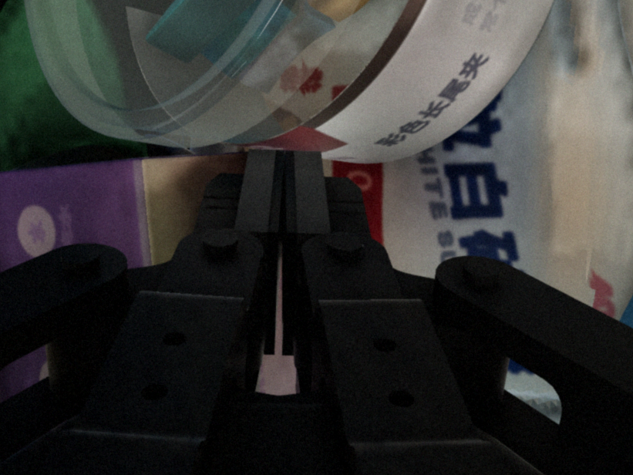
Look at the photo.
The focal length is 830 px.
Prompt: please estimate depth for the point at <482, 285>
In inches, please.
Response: 4.3 in or so.

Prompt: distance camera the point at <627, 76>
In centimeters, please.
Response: Depth: 16.9 cm.

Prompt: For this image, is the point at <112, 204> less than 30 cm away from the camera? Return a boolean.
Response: True

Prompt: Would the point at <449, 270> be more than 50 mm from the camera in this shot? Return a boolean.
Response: True

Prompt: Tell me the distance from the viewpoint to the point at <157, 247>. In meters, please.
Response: Depth: 0.142 m.

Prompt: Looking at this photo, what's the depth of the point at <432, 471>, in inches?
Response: 2.7 in from the camera.

